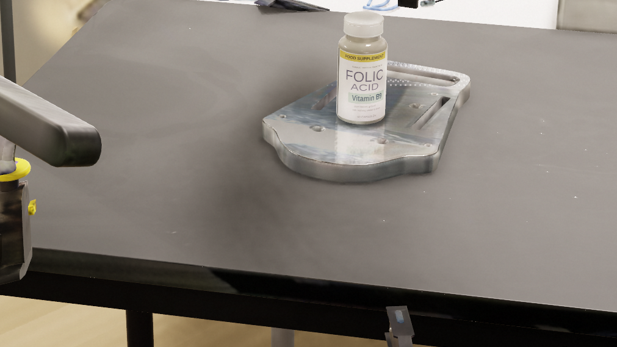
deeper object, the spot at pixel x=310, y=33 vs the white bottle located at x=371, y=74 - The spot at pixel x=310, y=33
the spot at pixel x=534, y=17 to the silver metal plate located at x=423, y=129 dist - 0.50m
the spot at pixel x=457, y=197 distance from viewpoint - 1.40m
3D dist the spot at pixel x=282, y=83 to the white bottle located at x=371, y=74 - 0.20m
